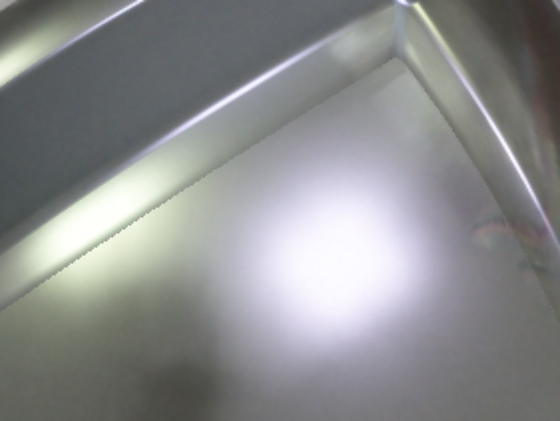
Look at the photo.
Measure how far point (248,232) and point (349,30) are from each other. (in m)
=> 0.050 m
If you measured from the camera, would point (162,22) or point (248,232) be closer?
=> point (162,22)
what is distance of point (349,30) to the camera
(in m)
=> 0.101 m
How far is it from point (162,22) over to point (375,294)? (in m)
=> 0.070 m
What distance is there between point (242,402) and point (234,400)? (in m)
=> 0.002 m
